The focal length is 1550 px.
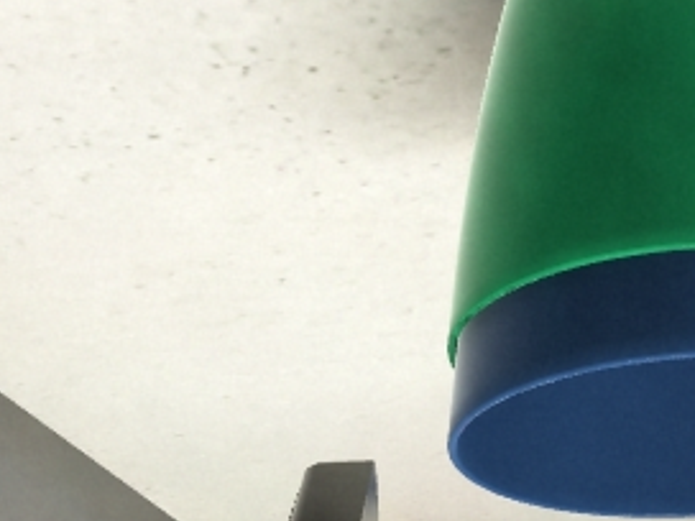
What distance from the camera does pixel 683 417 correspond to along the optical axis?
0.911ft

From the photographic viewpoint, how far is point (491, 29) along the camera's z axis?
1.009ft

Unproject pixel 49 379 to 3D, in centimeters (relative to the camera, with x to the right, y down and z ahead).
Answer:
(-9.0, 3.6, 48.8)

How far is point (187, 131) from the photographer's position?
348 mm

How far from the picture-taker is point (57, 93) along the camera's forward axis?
335 mm

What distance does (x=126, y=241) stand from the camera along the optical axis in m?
0.40

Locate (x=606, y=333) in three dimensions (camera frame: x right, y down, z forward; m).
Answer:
(0.035, 0.010, 0.211)

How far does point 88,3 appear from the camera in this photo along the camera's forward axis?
0.30m

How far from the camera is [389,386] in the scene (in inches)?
19.25

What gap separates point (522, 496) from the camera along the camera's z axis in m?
0.27
